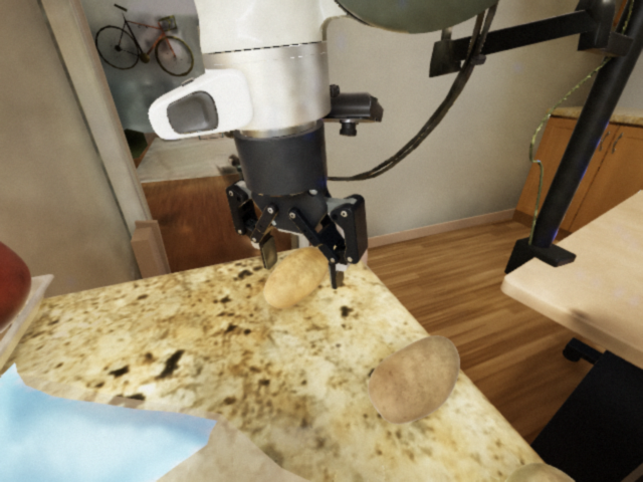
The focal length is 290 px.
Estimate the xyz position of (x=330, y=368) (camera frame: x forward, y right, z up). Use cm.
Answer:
(25.1, 0.7, -11.1)

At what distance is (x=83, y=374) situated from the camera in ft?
0.808

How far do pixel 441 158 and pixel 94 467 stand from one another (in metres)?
2.226

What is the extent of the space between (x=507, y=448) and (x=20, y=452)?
10.48 inches

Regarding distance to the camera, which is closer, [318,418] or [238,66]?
[238,66]

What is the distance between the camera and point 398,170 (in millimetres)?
1935

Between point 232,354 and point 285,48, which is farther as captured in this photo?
point 232,354

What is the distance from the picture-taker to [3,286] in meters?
0.248

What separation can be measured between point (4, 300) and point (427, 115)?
202.0 centimetres

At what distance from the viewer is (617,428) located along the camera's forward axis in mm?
876

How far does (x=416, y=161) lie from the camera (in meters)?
1.953

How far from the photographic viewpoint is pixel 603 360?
3.545 feet

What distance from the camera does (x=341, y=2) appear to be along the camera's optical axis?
0.373 ft

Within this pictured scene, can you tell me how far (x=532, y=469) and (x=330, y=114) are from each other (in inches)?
11.45

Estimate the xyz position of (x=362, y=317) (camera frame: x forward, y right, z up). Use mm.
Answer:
(303, 43, -81)

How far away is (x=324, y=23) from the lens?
18.4 centimetres

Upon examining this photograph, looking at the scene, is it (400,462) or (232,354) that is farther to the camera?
(232,354)

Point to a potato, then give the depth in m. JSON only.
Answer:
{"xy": [277, 291], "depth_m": 0.296}
